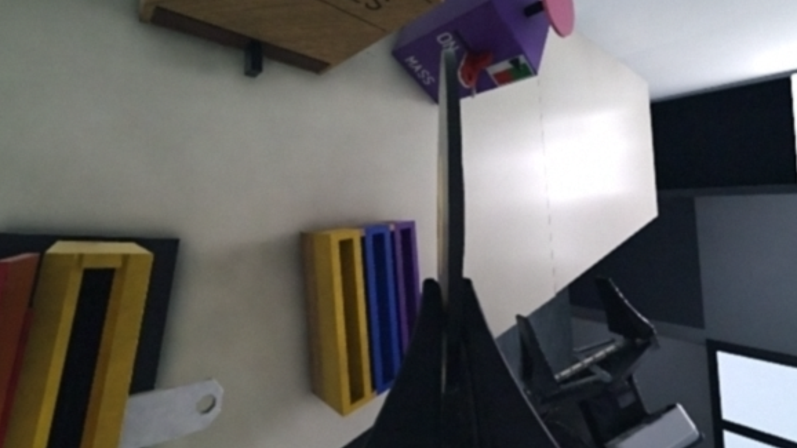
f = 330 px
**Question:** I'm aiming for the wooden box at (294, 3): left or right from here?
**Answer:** left

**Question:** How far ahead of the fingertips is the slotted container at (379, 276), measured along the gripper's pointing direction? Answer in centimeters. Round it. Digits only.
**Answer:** 15

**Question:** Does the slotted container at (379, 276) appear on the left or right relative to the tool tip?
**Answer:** left

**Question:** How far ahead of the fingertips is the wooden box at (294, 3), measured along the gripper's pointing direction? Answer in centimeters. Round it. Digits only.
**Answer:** 20

